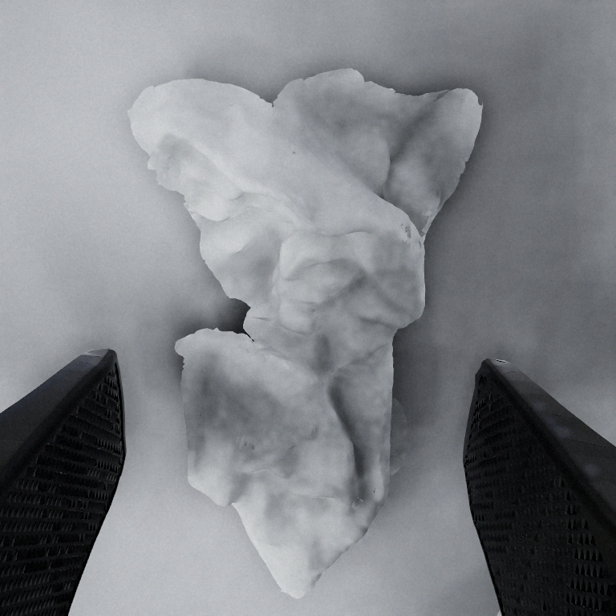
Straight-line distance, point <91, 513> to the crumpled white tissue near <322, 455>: 4 cm.
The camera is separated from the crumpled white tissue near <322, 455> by 12 cm.
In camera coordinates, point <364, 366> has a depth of 12 cm.
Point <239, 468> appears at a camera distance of 12 cm.
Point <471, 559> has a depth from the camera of 16 cm.
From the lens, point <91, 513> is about 11 cm away.
